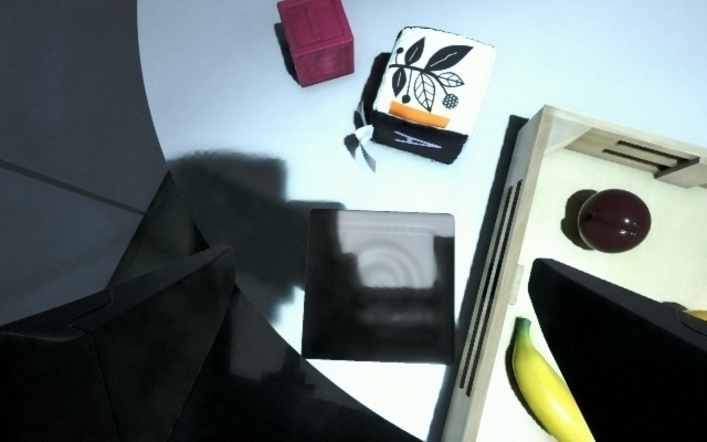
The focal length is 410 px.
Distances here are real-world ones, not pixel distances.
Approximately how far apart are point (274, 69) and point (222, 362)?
85.1cm

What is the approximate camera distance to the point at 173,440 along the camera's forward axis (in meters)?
1.00

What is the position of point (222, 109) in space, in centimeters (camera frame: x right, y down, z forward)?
(-12.3, -10.4, 38.2)

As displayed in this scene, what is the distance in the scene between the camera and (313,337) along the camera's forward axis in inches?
5.55

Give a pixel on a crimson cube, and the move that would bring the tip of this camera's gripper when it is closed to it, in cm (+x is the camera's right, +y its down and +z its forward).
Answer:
(308, 45), offset (-4.4, -15.7, 22.3)

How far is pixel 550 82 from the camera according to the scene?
1.261 ft

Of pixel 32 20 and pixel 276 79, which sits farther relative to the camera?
pixel 32 20

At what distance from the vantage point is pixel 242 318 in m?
1.04

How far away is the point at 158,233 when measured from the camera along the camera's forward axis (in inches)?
42.69

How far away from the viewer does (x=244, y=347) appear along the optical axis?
40.66 inches

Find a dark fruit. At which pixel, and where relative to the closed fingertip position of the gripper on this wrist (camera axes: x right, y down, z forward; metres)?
(623, 219), offset (0.196, -0.015, 0.195)

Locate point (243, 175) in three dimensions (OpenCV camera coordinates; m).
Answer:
(-0.100, -0.042, 0.371)

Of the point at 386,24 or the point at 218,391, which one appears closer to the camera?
the point at 386,24

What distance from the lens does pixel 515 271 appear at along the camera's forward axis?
30.3 centimetres

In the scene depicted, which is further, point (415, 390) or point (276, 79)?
point (276, 79)

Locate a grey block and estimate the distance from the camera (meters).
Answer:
(409, 294), 0.144 meters

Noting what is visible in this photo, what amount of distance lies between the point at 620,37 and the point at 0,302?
105.1cm

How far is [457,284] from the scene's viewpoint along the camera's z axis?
0.35 meters

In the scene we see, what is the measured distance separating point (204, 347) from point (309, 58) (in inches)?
11.77

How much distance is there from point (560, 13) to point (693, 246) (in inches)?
9.71
